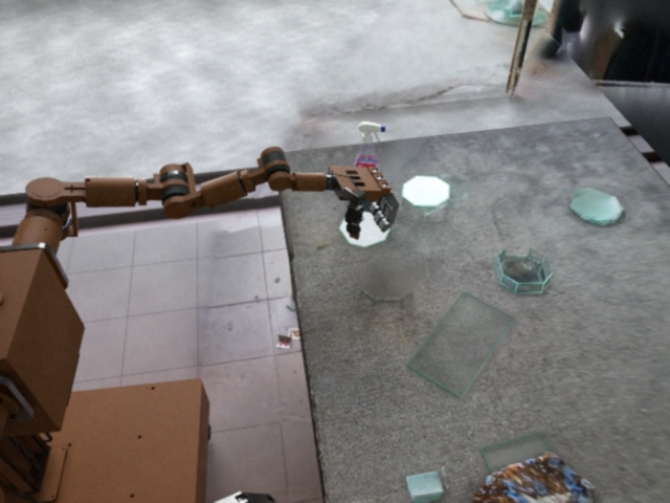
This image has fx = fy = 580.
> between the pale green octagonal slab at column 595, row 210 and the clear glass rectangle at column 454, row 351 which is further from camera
the pale green octagonal slab
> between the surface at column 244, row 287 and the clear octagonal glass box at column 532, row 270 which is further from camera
the surface at column 244, row 287
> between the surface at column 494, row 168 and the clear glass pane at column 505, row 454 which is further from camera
the surface at column 494, row 168
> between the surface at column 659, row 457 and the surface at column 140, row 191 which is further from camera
the surface at column 140, row 191
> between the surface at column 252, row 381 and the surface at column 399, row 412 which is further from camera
the surface at column 252, row 381
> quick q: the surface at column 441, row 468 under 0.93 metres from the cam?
no
